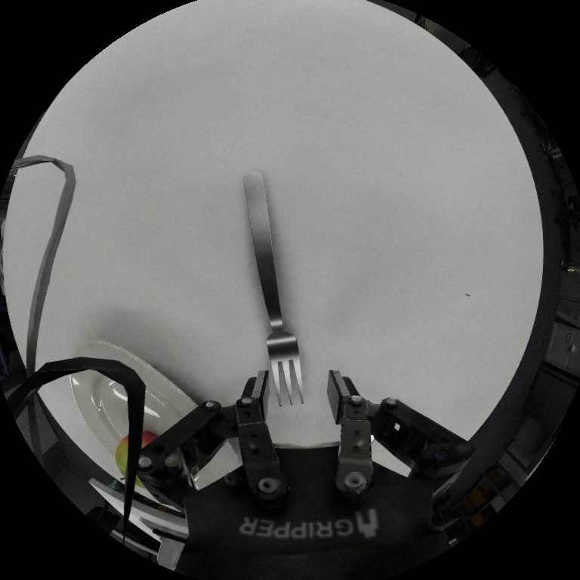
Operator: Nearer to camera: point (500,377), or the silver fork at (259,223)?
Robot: silver fork at (259,223)
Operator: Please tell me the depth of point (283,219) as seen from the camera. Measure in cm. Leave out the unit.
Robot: 15.6
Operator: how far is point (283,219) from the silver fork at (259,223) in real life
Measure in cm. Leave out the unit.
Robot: 1.9
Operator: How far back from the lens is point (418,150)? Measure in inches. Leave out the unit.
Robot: 5.7
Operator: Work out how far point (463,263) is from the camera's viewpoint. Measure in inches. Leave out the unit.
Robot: 6.3
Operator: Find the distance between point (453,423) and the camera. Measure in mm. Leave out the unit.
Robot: 185
